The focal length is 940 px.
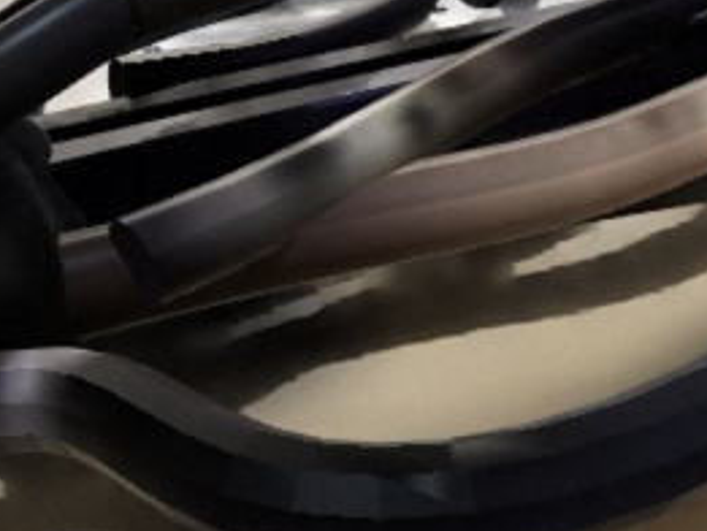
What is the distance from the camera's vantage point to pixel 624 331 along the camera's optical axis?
0.143 m

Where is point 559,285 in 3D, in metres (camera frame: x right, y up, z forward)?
(0.034, -0.004, 0.155)

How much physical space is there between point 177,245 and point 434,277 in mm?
58

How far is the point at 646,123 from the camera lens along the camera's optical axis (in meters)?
0.137

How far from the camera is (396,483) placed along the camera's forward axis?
0.260 ft

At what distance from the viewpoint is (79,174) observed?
13.0cm

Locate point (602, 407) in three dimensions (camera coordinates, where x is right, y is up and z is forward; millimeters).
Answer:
(23, -13, 86)

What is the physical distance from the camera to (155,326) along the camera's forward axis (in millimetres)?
151

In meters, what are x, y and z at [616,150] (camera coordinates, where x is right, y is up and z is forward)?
(0.037, 0.016, 0.134)

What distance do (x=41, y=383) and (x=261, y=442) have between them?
2.8 cm

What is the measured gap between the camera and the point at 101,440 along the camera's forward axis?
0.091 m

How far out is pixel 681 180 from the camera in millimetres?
140

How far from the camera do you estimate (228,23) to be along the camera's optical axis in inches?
10.83

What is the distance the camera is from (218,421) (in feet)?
0.285
